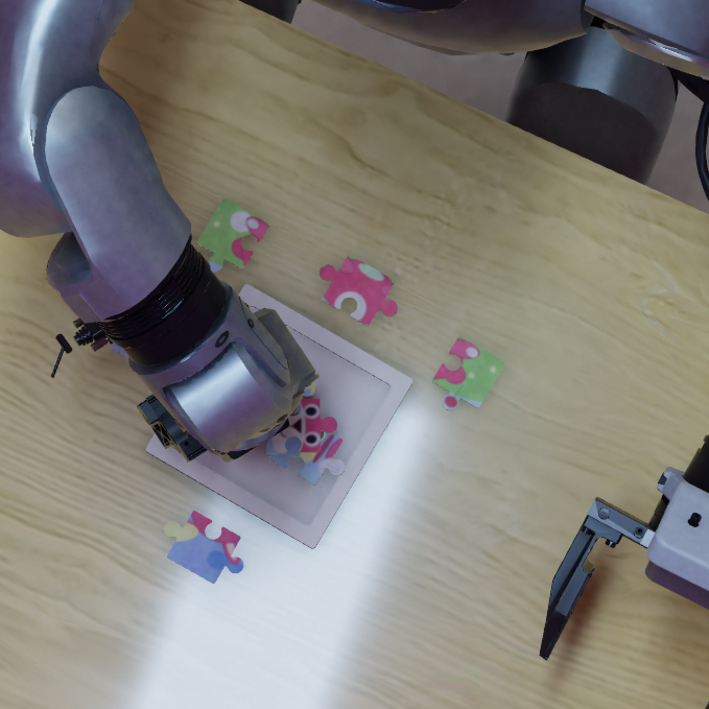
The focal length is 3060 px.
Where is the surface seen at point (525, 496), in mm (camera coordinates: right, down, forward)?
(95, 79, 1695)

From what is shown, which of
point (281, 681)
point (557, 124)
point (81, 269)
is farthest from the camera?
point (557, 124)

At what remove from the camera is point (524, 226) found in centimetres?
172.2

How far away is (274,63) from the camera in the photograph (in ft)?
5.701

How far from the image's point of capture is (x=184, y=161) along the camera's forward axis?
1727mm

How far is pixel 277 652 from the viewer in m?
1.679

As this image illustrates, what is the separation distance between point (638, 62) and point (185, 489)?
369 millimetres

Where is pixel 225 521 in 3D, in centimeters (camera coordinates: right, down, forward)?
(-7.2, 9.2, 169.1)

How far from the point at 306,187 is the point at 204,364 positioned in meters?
0.341

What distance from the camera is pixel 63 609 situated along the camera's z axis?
66.22 inches

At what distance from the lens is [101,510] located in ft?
5.551

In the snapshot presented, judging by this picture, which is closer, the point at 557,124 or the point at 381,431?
the point at 381,431

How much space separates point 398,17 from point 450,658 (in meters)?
0.397

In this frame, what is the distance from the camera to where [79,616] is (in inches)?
66.20

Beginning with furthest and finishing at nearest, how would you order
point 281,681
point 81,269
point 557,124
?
point 557,124
point 281,681
point 81,269

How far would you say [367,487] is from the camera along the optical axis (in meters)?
1.695

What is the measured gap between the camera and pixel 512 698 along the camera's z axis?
65.95 inches

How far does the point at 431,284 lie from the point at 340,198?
7.1cm

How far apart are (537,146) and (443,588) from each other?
256 millimetres

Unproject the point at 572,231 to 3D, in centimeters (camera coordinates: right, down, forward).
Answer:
(12.3, -6.9, 172.2)

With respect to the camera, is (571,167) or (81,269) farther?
(571,167)

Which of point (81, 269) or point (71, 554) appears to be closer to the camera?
point (81, 269)

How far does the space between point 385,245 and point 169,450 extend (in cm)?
16.7
